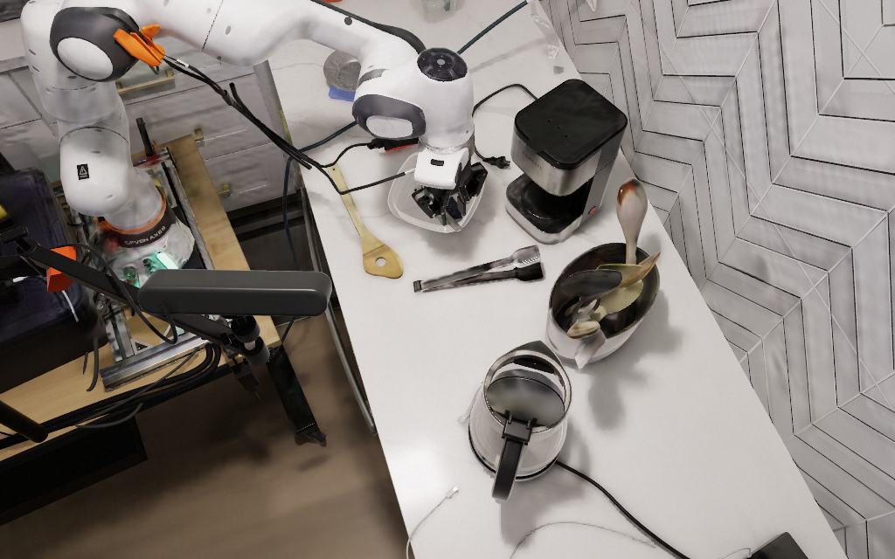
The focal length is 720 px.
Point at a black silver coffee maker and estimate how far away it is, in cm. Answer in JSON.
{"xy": [580, 122], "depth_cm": 118.3}
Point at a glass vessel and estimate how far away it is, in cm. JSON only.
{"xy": [513, 439], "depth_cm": 98.2}
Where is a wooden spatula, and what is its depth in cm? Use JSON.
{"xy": [377, 251], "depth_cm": 136.1}
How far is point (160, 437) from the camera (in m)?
2.137
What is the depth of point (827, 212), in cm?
93.1
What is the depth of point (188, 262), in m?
1.518
